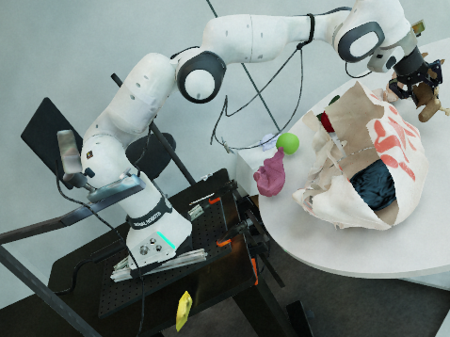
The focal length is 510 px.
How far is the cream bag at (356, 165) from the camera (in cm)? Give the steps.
Physical span ≈ 32.7 cm
Edges: (319, 218), (397, 109)
Apparent span = sqrt((397 - 319)^2 + (218 - 109)^2) = 134 px
Depth = focal length * physical span / apparent span = 510 * 32.7 / 134 = 124.5 cm
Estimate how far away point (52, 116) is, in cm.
238.0
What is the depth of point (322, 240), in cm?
133.0
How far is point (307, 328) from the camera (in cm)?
204.1
